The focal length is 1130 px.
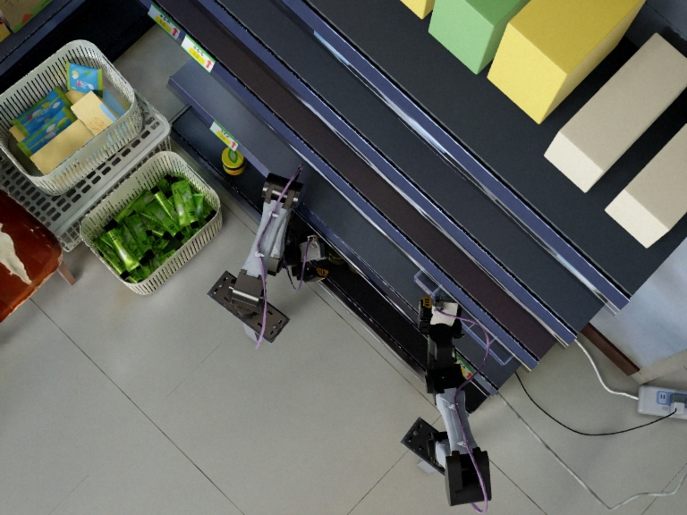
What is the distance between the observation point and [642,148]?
5.594ft

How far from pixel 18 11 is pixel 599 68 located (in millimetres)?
1793

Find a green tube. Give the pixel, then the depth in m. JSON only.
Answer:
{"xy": [120, 266], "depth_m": 3.268}

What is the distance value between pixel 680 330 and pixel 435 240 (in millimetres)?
758

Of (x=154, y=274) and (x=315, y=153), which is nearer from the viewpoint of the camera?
(x=315, y=153)

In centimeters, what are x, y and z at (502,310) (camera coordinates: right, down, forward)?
(33.3, 11.1, 235.8)

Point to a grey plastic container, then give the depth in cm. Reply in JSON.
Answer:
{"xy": [131, 163], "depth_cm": 315.0}

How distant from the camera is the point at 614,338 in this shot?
10.449 feet

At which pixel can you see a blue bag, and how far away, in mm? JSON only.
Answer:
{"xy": [75, 76], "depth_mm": 3078}

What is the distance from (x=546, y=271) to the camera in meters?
2.019

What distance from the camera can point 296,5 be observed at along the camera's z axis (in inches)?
69.24

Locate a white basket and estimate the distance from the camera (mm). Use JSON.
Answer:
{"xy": [85, 155], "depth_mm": 2996}

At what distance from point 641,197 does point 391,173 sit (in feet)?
1.958

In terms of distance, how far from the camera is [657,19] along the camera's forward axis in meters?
1.646

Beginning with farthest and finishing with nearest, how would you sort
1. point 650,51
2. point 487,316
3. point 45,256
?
point 45,256
point 487,316
point 650,51

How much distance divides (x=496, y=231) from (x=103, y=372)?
162.8cm

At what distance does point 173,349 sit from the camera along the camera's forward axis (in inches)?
129.91

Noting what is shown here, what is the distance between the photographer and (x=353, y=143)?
2.086m

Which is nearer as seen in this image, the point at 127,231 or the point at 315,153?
the point at 315,153

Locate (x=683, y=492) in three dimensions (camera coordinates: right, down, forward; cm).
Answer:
(98.3, 67.8, 325.0)

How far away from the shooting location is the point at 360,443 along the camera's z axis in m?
3.255
